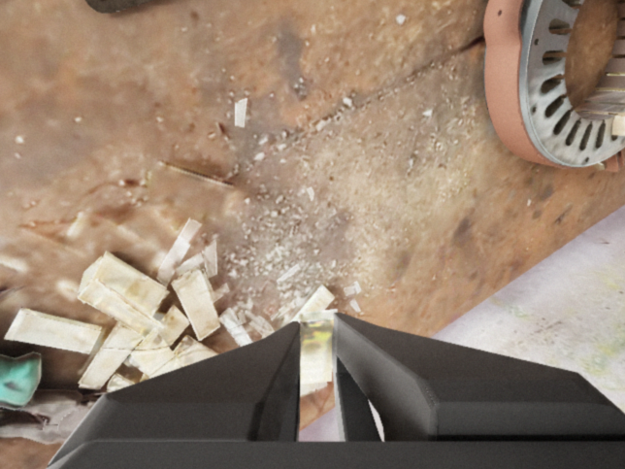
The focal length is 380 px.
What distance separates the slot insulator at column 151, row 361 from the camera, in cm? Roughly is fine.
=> 19
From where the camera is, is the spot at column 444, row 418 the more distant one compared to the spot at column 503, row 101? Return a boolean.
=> False
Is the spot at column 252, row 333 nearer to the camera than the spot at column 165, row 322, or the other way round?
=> spot at column 165, row 322
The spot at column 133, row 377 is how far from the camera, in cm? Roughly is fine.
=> 20
